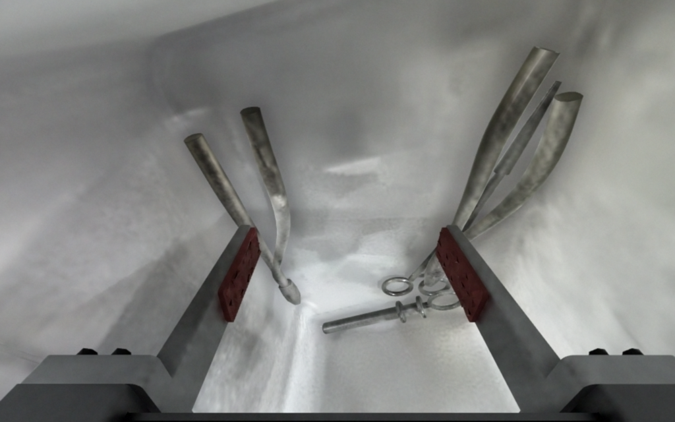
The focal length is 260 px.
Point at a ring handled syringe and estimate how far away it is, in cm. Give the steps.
Location: (362, 319)
Endpoints: (322, 328), (434, 304)
Apparent size = sqrt((434 - 322)^2 + (328 - 304)^2) = 115 px
Physical size ≈ 10.3 cm
Distance from the camera = focal length * physical size / apparent size = 260 * 10.3 / 115 = 23.3 cm
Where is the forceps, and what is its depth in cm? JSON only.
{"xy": [230, 201], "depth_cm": 13.4}
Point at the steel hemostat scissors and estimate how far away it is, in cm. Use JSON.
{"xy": [502, 165], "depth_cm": 12.2}
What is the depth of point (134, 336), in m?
0.09
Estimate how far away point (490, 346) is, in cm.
8.6
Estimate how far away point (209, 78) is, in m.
0.10
